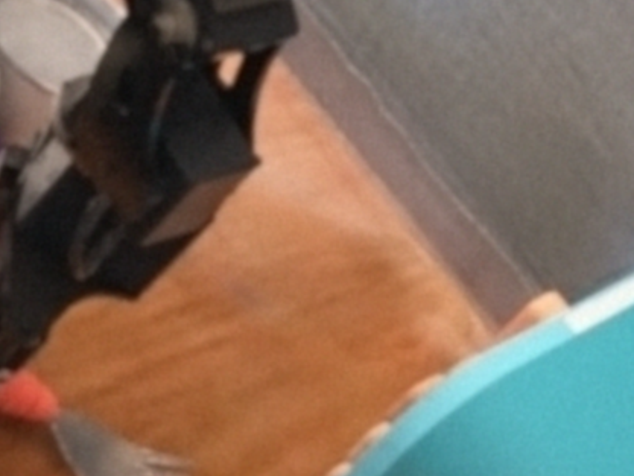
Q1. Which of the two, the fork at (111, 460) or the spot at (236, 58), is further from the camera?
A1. The spot at (236, 58)

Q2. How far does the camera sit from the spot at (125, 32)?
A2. 0.76 meters

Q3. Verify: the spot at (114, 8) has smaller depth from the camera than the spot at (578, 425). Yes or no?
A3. No

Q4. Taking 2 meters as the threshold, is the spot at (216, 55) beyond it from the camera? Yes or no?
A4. No

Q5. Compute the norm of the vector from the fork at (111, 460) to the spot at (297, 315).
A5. 0.12 meters

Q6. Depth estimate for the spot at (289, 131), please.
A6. 1.06 meters

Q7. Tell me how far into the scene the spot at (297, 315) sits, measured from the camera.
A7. 1.00 meters

